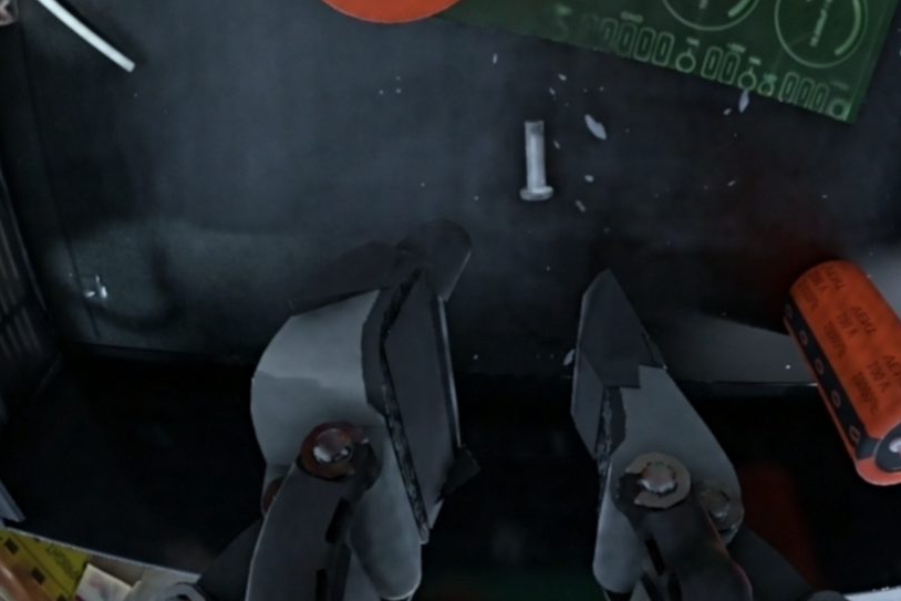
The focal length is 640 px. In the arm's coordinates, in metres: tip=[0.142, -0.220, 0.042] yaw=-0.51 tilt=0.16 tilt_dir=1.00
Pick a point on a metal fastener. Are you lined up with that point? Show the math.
Metal fastener: at (537, 137)
Going straight down, the gripper lands at: (523, 176)
Error right in the image ≈ 0.005 m
Error up in the image ≈ 0.014 m
Image right, in the arm's axes = (cos(yaw), sin(yaw)) = (cos(-0.51), sin(-0.51)) = (0.873, -0.488)
Image up, in the arm's axes = (-sin(yaw), cos(yaw)) = (0.488, 0.873)
Move = error right · image right + error up · image up = 0.005 · (0.873, -0.488) + 0.014 · (0.488, 0.873) = (0.011, 0.010) m
New position = tip + move = (0.142, -0.220) + (0.011, 0.010) = (0.153, -0.210) m
Distance to move = √(0.011² + 0.010²) = 0.015 m
Lined up (within 0.02 m)? 0.015 < 0.02, so yes
